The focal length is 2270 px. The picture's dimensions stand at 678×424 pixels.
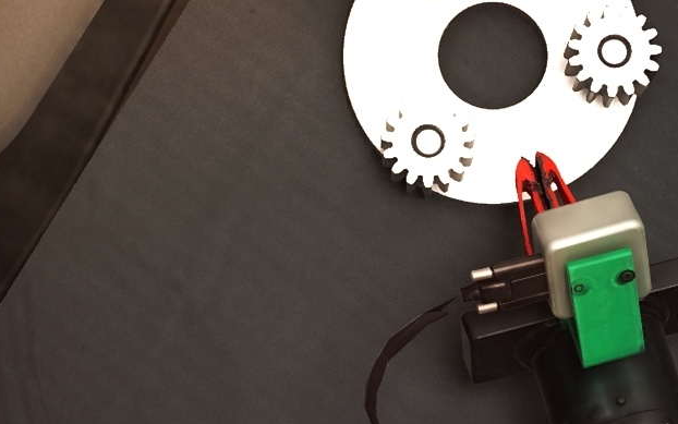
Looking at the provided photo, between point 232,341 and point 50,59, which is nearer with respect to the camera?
point 50,59

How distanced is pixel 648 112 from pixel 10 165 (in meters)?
0.70

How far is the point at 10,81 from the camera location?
45.5 cm

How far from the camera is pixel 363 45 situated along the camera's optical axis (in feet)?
3.43

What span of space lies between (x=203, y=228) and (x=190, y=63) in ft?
0.25

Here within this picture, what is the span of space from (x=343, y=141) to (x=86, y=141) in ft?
2.04

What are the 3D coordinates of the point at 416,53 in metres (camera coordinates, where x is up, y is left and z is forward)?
(0.073, -0.036, 1.045)

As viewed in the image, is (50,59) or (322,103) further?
(322,103)

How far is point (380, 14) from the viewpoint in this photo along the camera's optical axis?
1.05 m

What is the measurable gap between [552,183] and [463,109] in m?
0.06

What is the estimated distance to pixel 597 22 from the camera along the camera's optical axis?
101.9cm

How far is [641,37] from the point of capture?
101.7cm

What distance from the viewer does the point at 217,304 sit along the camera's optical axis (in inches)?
40.87

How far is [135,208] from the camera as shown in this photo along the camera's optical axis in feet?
3.43

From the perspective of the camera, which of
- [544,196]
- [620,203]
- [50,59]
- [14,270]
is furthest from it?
[14,270]

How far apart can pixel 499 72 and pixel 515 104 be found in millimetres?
16

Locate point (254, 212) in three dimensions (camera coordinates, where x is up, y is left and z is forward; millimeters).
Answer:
(0, 39, 1044)

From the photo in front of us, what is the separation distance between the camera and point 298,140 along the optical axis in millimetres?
1048

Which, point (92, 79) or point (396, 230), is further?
point (92, 79)

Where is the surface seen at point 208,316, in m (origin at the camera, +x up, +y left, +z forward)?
(-0.048, 0.060, 1.038)

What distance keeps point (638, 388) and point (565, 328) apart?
1.60 inches

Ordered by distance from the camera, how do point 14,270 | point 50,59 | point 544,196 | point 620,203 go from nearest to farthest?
point 50,59 < point 620,203 < point 544,196 < point 14,270

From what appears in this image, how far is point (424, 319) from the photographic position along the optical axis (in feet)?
2.99
